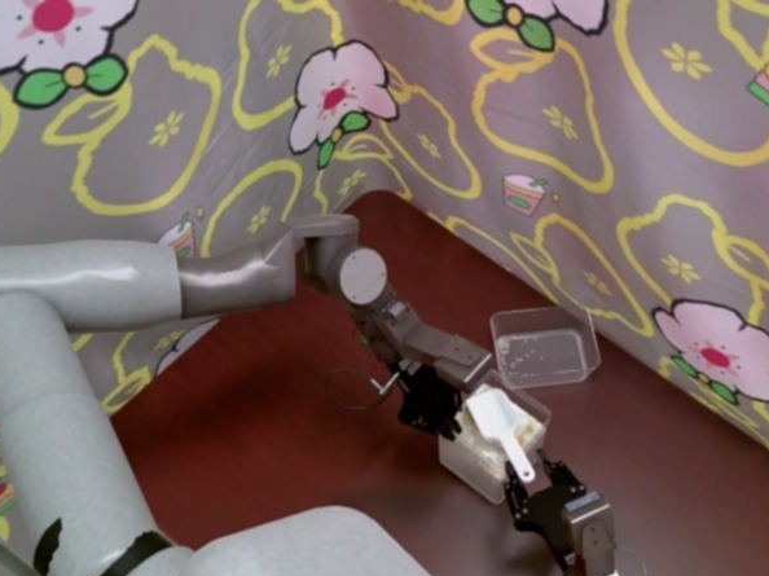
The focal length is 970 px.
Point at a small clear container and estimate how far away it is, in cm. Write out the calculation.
Location: (567, 364)
Edges: (496, 352), (595, 341)
Apparent size = √((595 - 496)² + (352 - 341)²) = 100 px
Real size ≈ 14.2 cm
Distance from the camera = focal length · real size / apparent size = 970 · 14.2 / 100 = 137.7 cm
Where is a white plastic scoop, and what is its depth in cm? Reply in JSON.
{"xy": [502, 425], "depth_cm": 122.0}
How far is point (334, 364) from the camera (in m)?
1.366
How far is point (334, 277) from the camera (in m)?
0.996
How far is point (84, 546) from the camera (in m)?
0.740
